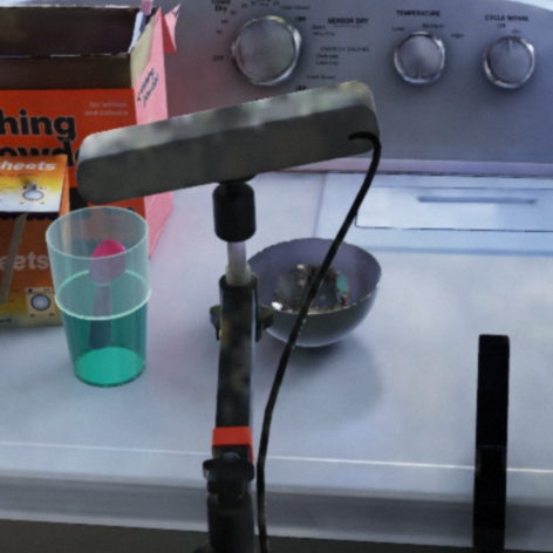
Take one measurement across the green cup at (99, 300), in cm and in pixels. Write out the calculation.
Actual size ≈ 15.6 cm
Edges: (96, 206), (103, 387)
Apparent size = √((103 - 96)² + (387 - 206)²) = 181 px
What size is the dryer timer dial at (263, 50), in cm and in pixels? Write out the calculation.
Actual size ≈ 7.2 cm
Edges: (231, 50), (303, 50)
Apparent size = 303 - 231 = 72 px
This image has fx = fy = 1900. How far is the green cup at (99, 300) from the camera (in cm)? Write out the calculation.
Distance from the camera = focal length · actual size / apparent size = 1900 · 15.6 / 181 = 163.8 cm
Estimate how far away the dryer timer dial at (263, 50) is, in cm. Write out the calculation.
Distance from the camera = focal length · actual size / apparent size = 1900 · 7.2 / 72 = 190.0 cm
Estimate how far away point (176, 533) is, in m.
1.548
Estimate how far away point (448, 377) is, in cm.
161.6
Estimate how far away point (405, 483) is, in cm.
149.3
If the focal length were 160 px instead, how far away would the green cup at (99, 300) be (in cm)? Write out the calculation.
Distance from the camera = focal length · actual size / apparent size = 160 · 15.6 / 181 = 13.8 cm
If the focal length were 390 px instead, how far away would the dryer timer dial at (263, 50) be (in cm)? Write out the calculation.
Distance from the camera = focal length · actual size / apparent size = 390 · 7.2 / 72 = 39.0 cm
